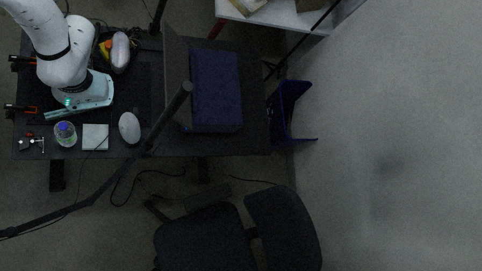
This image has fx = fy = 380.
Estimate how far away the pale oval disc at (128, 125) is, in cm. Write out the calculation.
Actual span ≈ 13.2 cm
Edge pixels: (127, 111), (131, 144)
Apparent span = √((131 - 127)² + (144 - 111)²) = 33 px
Depth = focal length · actual span / apparent span = 380 · 13.2 / 33 = 152.0 cm
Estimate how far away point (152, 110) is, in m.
1.668
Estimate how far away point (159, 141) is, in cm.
164.2
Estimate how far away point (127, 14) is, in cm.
261.1
